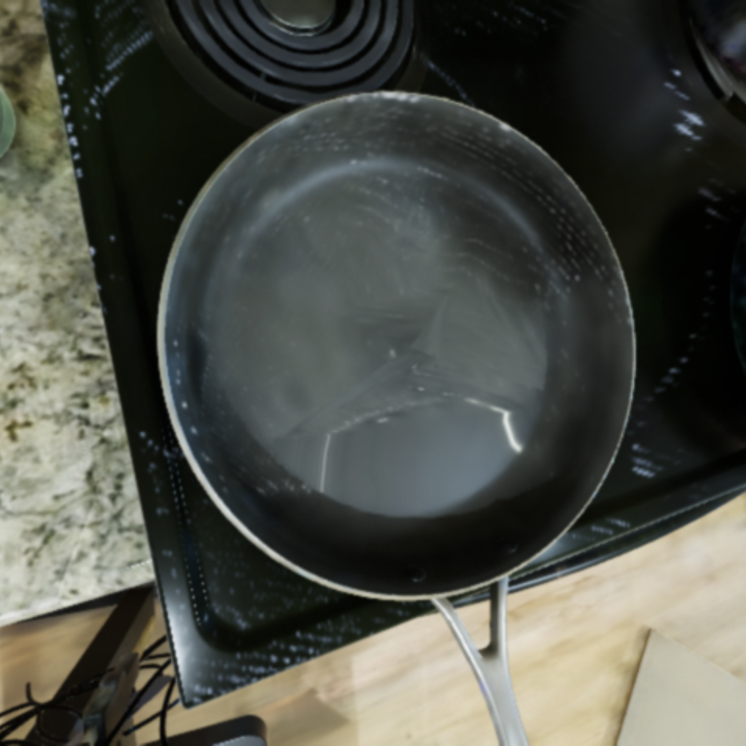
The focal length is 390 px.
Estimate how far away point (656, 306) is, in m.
0.328
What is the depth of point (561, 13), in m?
0.317
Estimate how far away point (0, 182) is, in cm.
25.1
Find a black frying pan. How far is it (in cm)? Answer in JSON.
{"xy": [459, 305], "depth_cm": 26.3}
